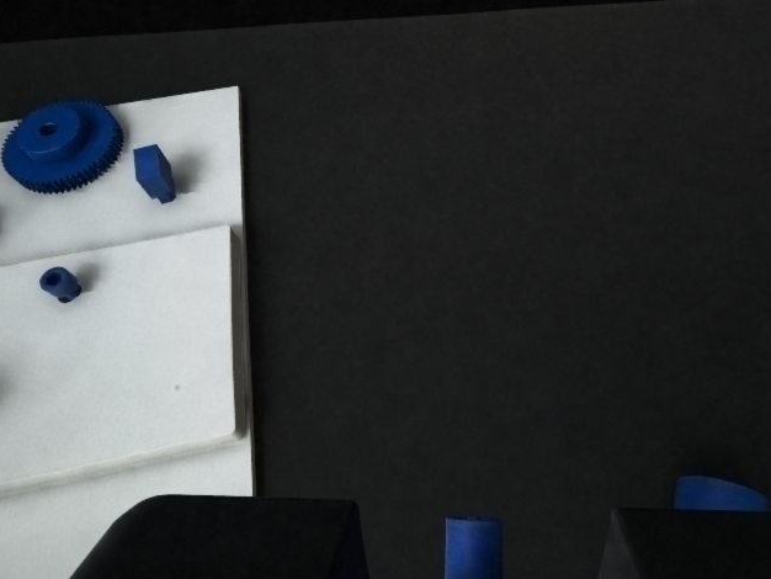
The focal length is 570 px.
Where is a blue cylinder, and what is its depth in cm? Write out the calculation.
Position in the image: (480, 556)
Endpoints: (446, 567), (502, 567)
Size in the image = 502 - 446 = 56 px
Physical size ≈ 1.4 cm
Distance = focal length · physical size / size in the image = 570 · 1.4 / 56 = 14.2 cm
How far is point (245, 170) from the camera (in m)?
0.332
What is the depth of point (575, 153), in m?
0.335
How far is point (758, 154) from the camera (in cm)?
33.2
